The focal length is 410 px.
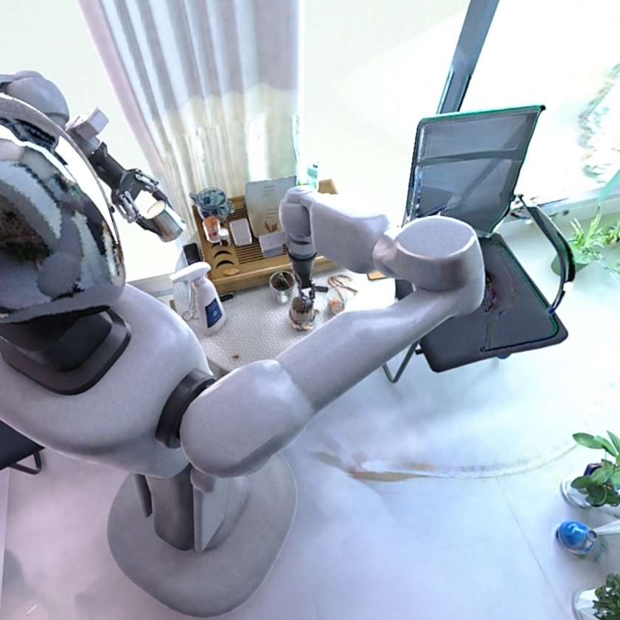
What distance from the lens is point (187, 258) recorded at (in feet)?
4.093

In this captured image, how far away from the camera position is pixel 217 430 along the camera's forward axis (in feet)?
1.402

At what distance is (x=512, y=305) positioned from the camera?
149.7 centimetres

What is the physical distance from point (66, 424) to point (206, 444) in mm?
145

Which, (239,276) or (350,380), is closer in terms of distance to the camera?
(350,380)

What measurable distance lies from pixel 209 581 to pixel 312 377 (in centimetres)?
101.0

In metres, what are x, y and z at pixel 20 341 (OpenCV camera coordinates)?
(-0.281, 0.030, 0.386)

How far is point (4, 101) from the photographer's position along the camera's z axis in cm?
29.3

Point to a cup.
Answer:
(284, 283)

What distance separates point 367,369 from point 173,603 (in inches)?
42.91

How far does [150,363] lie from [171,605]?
3.460ft

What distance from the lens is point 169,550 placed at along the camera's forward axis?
45.72 inches

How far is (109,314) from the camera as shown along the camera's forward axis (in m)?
0.463

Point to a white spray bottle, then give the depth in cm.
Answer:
(217,314), 108.8 cm

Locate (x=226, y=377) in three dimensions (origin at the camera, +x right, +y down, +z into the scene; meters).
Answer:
(-0.097, 0.079, 0.467)

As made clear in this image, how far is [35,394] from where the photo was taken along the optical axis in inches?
16.68

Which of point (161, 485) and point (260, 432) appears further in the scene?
point (161, 485)

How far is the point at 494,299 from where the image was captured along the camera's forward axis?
1509 mm

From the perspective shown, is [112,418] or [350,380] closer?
[112,418]
